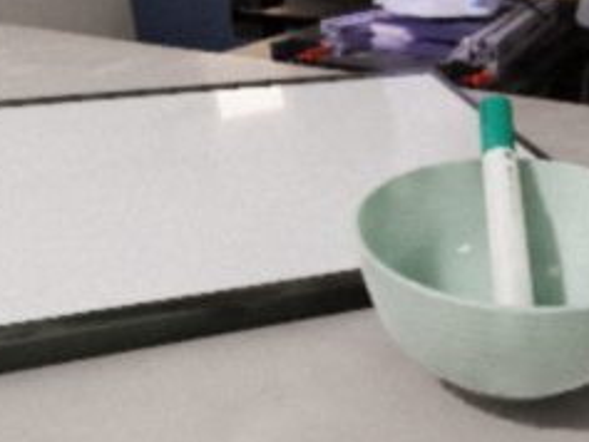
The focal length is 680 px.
So which is further, the marker near <508, 261> or pixel <127, 269>?
Pixel <127, 269>
So which is further, pixel <75, 222> or the green bowl near <431, 227>?
Pixel <75, 222>
So which is further, pixel <401, 73> or pixel <468, 254>?
Pixel <401, 73>
So which is further, pixel <38, 324> or pixel <575, 115>?
Pixel <575, 115>
